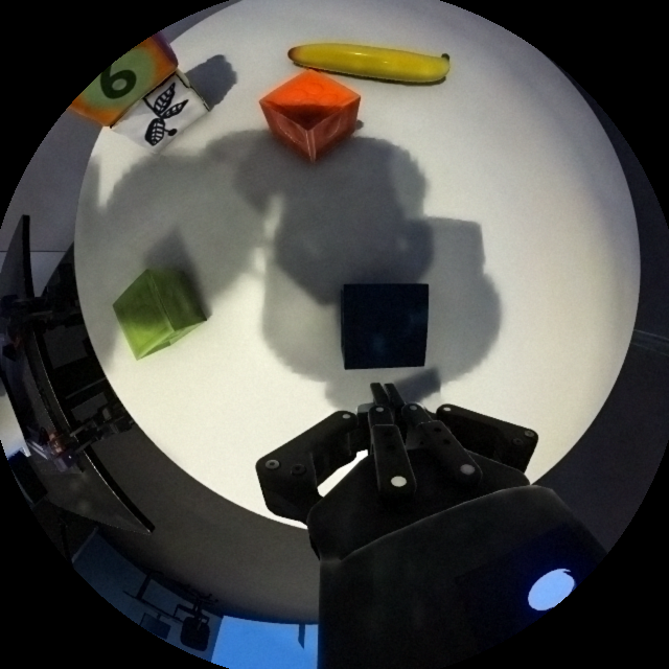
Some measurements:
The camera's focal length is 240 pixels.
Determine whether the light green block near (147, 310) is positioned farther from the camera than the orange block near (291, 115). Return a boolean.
true
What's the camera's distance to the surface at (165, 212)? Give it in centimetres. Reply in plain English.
The image puts the surface at (165, 212) at a depth of 17.6cm.
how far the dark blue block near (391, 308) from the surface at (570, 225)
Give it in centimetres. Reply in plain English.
The straight-line distance between the dark blue block near (391, 308) and the surface at (570, 225) is 29.3cm.
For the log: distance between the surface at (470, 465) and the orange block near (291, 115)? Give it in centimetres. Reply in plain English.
The orange block near (291, 115) lies at a distance from the surface at (470, 465) of about 21.9cm.
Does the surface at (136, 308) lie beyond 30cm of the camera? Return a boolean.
false
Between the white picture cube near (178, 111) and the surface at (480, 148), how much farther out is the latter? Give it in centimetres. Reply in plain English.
How much farther the surface at (480, 148) is than the white picture cube near (178, 111) from the camera: 4.2cm.
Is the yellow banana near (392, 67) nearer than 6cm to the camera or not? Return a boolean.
false
